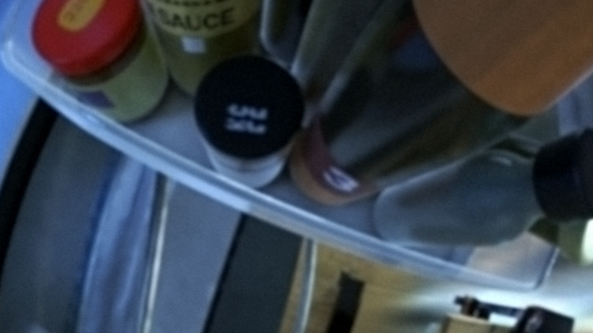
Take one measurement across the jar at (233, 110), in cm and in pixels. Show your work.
Physical span ≈ 4.7 cm
Edges: (195, 91), (294, 141)
Span in the image = √((294 − 195)² + (141 − 91)²) = 111 px
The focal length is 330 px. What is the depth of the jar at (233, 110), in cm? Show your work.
Distance = focal length × physical span ÷ span in the image = 330 × 4.7 ÷ 111 = 14.0 cm
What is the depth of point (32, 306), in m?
0.192
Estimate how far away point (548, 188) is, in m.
0.087
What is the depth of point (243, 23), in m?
0.155
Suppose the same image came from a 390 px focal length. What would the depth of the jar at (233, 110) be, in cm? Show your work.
Distance = focal length × physical span ÷ span in the image = 390 × 4.7 ÷ 111 = 16.5 cm
